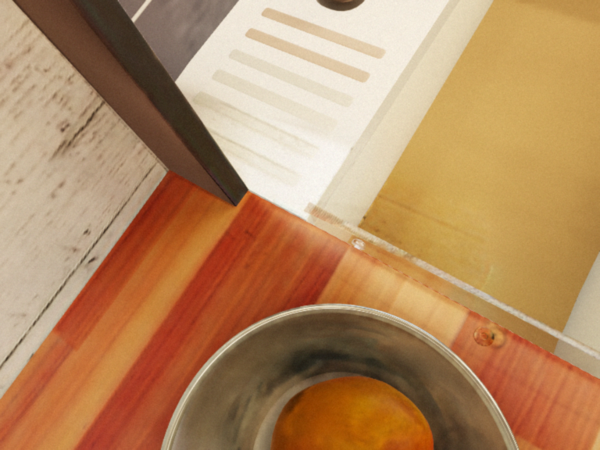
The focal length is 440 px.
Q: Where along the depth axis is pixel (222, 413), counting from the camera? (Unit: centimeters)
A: 17.7 cm
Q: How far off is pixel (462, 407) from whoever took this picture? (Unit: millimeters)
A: 160 mm
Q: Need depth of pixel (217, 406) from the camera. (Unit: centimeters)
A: 17.2 cm
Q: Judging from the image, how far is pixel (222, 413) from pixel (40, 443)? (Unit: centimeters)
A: 9.3 cm
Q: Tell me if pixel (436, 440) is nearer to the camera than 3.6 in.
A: no
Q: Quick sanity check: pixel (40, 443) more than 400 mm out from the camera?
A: no
